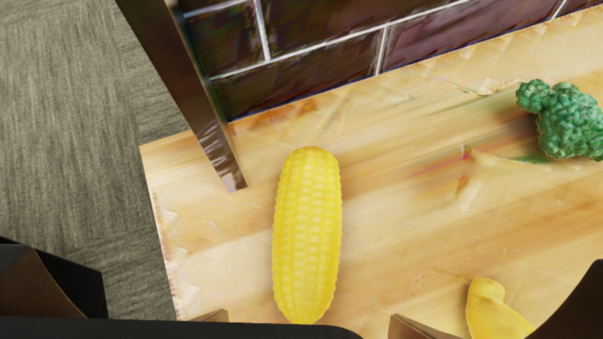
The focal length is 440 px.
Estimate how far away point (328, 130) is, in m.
0.268
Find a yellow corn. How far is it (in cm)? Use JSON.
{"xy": [307, 286], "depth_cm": 20.5}
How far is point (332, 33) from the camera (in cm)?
22.9
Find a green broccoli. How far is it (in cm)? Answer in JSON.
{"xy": [579, 121], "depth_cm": 22.2}
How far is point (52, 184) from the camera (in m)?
0.877
